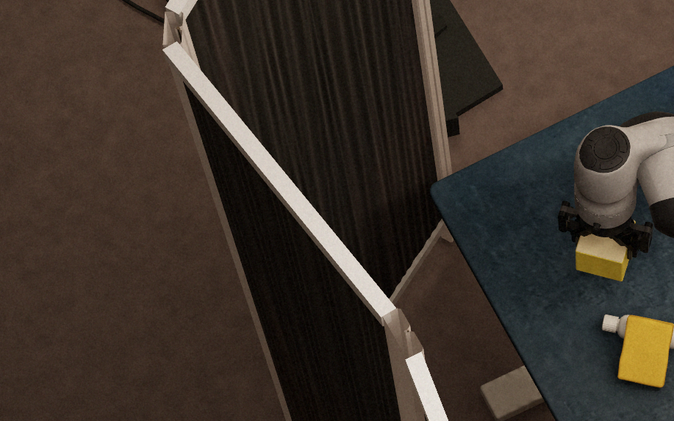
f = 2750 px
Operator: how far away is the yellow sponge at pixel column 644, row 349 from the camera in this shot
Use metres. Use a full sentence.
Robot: From the lens, the yellow sponge at pixel column 644, row 349 is about 4.07 meters away.
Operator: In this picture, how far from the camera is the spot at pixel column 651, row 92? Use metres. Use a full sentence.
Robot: The spot at pixel column 651, row 92 is at a depth of 4.30 meters.
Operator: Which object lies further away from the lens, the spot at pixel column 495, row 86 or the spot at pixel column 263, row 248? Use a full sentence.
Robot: Comparing the spot at pixel column 495, row 86 with the spot at pixel column 263, row 248, the object at greater depth is the spot at pixel column 495, row 86.
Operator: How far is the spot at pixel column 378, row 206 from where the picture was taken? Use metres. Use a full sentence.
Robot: The spot at pixel column 378, row 206 lies at roughly 4.51 meters from the camera.
